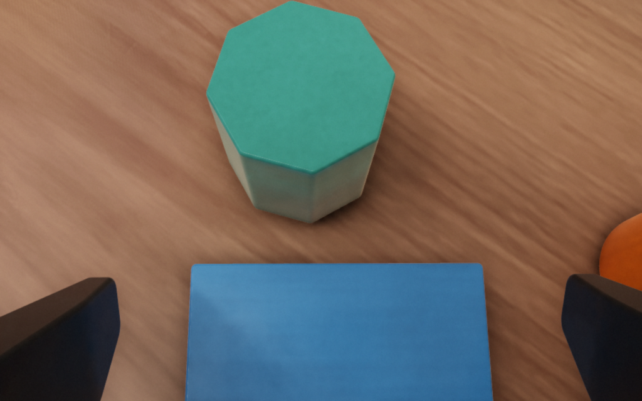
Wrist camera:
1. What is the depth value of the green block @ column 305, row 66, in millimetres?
Roughly 126 millimetres.
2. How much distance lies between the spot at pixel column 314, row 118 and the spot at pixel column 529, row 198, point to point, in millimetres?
Roughly 70 millimetres.
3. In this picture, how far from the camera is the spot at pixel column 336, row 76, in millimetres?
Roughly 125 millimetres.
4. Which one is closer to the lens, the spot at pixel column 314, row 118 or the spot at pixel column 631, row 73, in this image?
The spot at pixel column 314, row 118.
